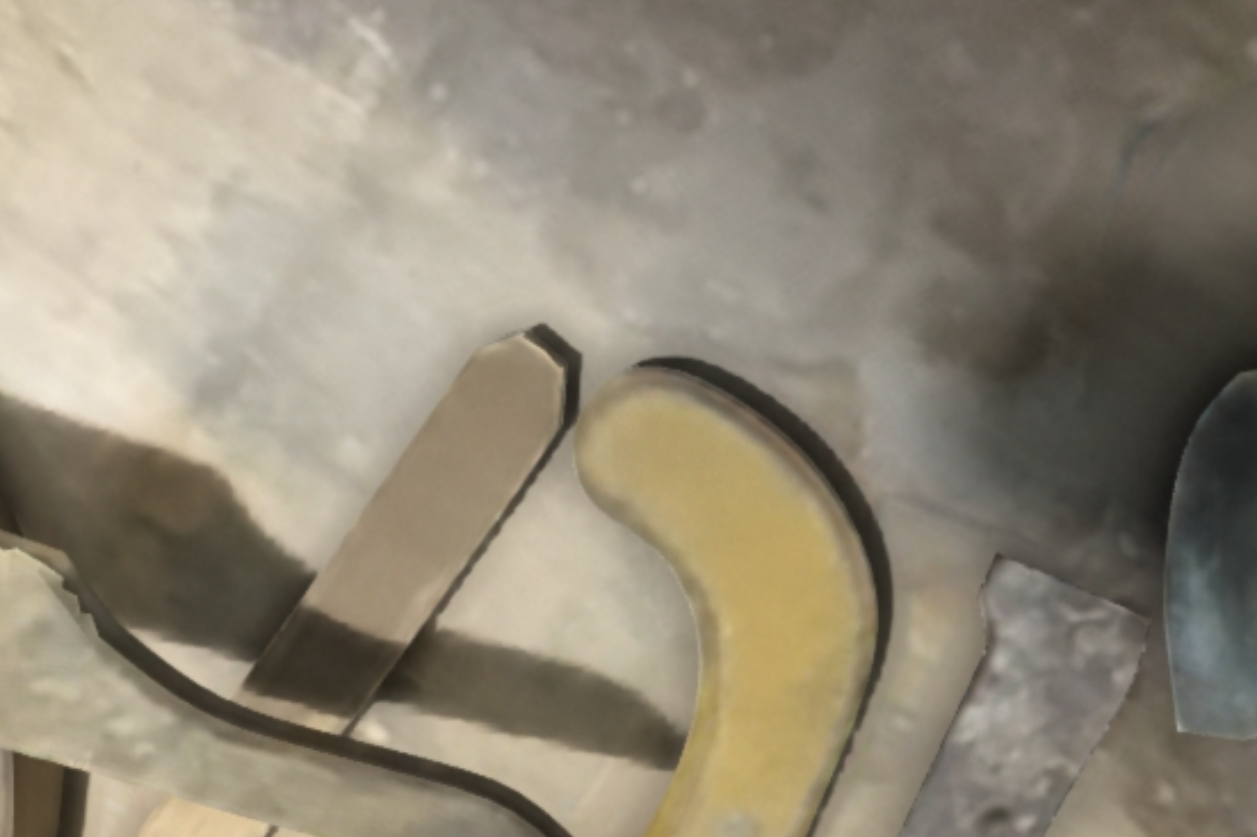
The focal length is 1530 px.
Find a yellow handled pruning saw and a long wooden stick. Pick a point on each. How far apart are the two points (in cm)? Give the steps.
Yellow handled pruning saw: pixel (763, 676), depth ~ 36.8 cm
Long wooden stick: pixel (338, 673), depth ~ 38.2 cm
Offset in the image plane ~ 10.4 cm
Depth offset = 38.2 - 36.8 = 1.4 cm
Distance = sqrt(offset in the image plane**2 + depth offset**2) = sqrt(10.4**2 + 1.4**2) = 10.5 cm
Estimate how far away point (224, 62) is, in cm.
36.7
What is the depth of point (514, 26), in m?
0.361
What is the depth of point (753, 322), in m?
0.372
